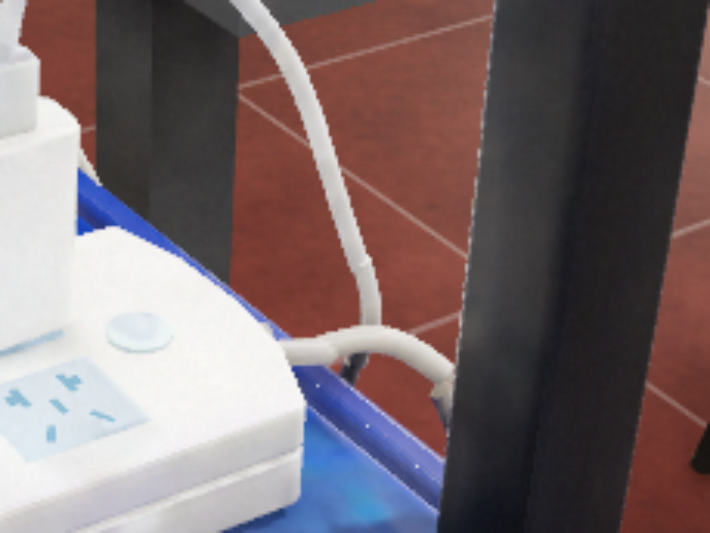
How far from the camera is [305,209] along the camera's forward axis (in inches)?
86.33

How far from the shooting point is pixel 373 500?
536mm

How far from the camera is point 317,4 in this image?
74.8 cm

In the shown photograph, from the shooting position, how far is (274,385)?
1.688 ft

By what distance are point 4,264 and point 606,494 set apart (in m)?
0.151

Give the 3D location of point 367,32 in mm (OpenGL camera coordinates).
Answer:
(15, 283, -2561)

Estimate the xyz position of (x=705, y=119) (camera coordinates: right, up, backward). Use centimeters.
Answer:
(40.0, 16.8, -242.6)

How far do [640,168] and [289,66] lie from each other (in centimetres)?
12.3

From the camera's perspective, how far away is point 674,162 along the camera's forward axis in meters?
0.444

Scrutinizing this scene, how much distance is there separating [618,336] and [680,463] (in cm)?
143.0

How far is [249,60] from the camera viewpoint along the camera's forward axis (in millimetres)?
2476

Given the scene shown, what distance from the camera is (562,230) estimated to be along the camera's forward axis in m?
0.433

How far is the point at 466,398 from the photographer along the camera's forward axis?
47.7 centimetres
